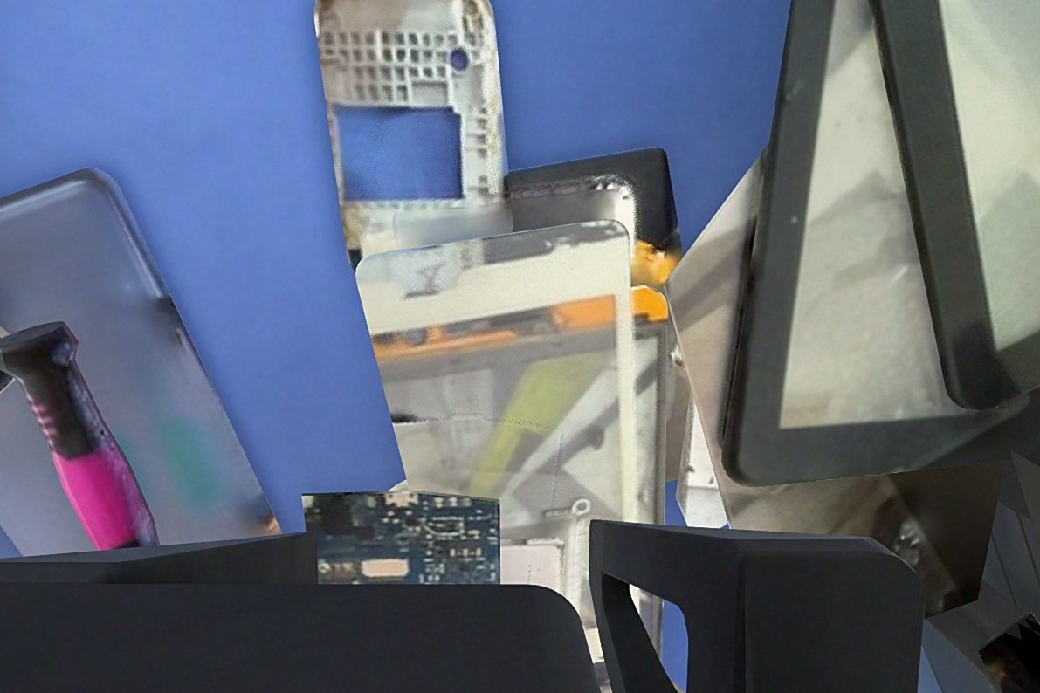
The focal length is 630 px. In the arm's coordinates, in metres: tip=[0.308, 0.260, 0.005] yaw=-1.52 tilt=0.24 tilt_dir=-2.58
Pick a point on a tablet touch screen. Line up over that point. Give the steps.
Tablet touch screen: at (826, 371)
Where the gripper would land: (449, 522)
Gap right in the image ~ 0.101 m
Gap up in the image ~ 0.032 m
Image right, in the arm's axes = (cos(yaw), sin(yaw)) = (cos(-1.52), sin(-1.52)) = (0.051, -0.999)
Image up, in the arm's axes = (-sin(yaw), cos(yaw)) = (0.999, 0.051)
Move = gap right * image right + gap up * image up = 0.101 * (0.051, -0.999) + 0.032 * (0.999, 0.051) = (0.037, -0.099) m
New position = tip + move = (0.308, 0.260) + (0.037, -0.099) = (0.345, 0.161) m
Length of the move = sqrt(0.037**2 + (-0.099)**2) = 0.106 m
Lined up before moving (within 0.02 m)? 0.106 >= 0.02, so no
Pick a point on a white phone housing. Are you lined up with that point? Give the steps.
White phone housing: at (389, 145)
Where the gripper would land: (449, 522)
Gap right in the image ~ -0.011 m
Gap up in the image ~ 0.089 m
Image right, in the arm's axes = (cos(yaw), sin(yaw)) = (cos(-1.52), sin(-1.52)) = (0.051, -0.999)
Image up, in the arm's axes = (-sin(yaw), cos(yaw)) = (0.999, 0.051)
Move = gap right * image right + gap up * image up = -0.011 * (0.051, -0.999) + 0.089 * (0.999, 0.051) = (0.088, 0.016) m
New position = tip + move = (0.308, 0.260) + (0.088, 0.016) = (0.396, 0.276) m
Length of the move = sqrt(0.088**2 + 0.016**2) = 0.089 m
Lined up (within 0.02 m)? 0.089 >= 0.02, so no
